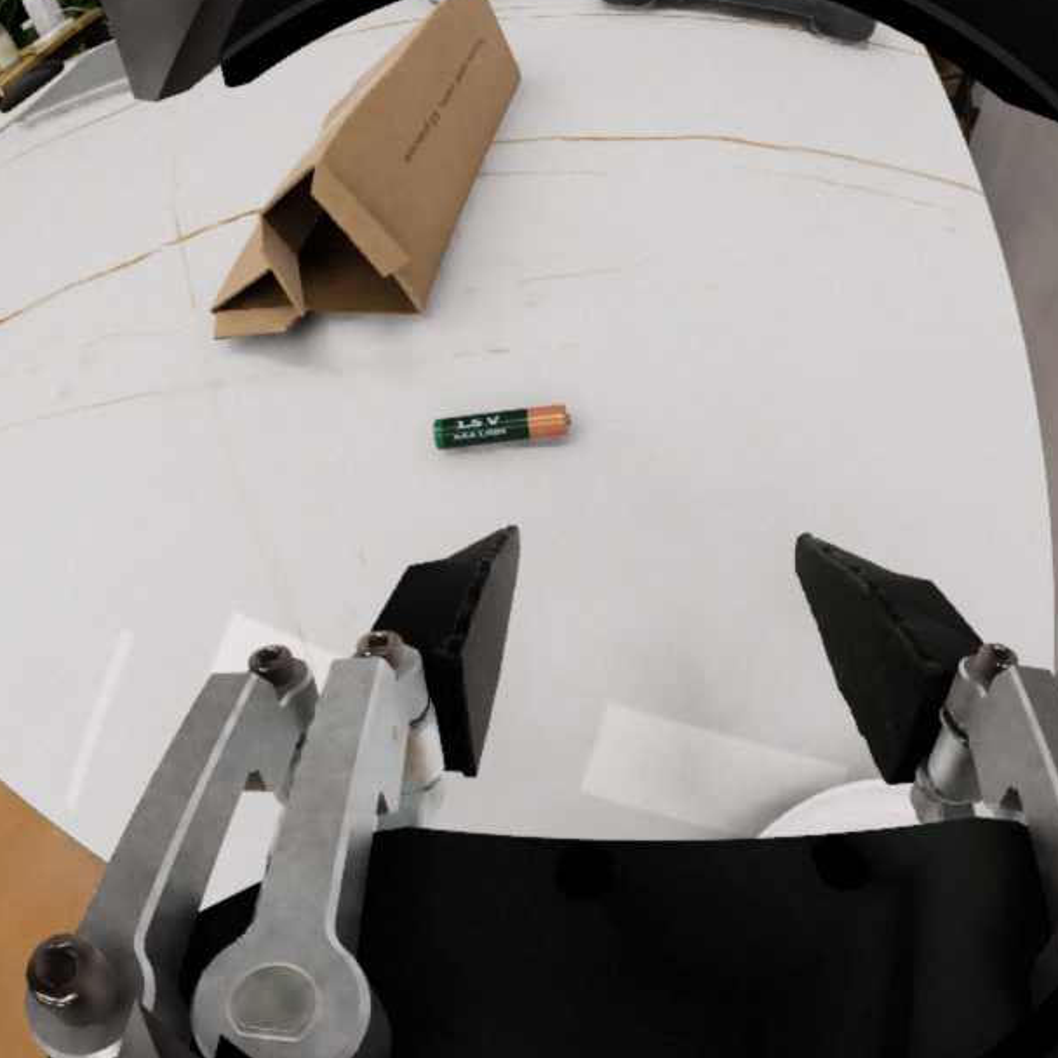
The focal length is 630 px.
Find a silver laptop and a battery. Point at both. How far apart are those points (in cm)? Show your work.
Silver laptop: at (107, 66), depth ≈ 40.1 cm
Battery: at (547, 423), depth ≈ 19.5 cm
Gap across the image ≈ 72.7 cm
Depth gap = 40.1 - 19.5 = 20.6 cm
Total distance = √(gap across the image² + depth gap²) = √(72.7² + 20.6²) = 75.6 cm
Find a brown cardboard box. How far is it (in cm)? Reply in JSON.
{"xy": [435, 131], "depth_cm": 21.7}
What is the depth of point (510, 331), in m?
0.222
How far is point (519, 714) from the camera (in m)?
0.173
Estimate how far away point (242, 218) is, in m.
0.265
